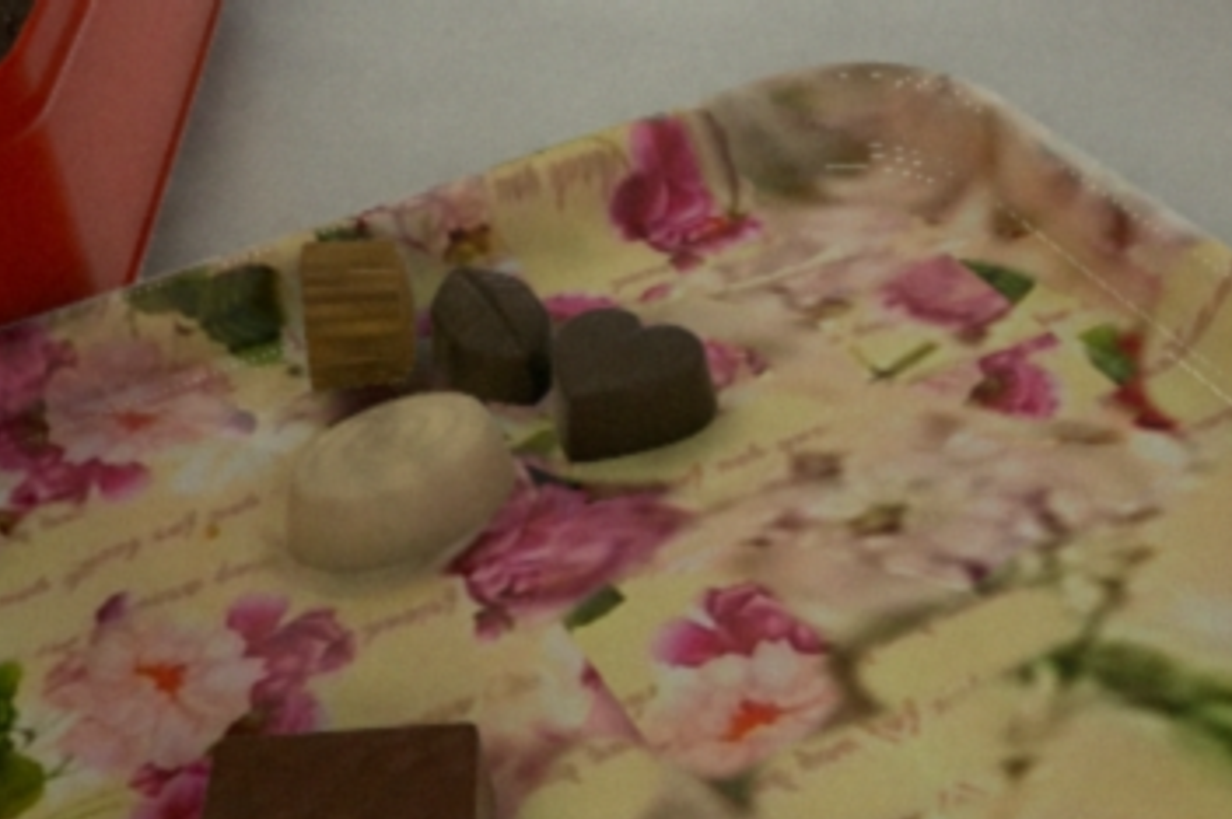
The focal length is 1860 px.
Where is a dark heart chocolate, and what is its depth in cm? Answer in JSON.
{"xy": [656, 400], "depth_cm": 29.2}
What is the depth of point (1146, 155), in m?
0.35
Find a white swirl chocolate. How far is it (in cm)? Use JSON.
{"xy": [460, 474], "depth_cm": 28.3}
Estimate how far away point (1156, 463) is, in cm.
28.1
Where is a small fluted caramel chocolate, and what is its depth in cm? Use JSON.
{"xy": [341, 330], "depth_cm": 30.6}
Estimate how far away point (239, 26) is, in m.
0.44
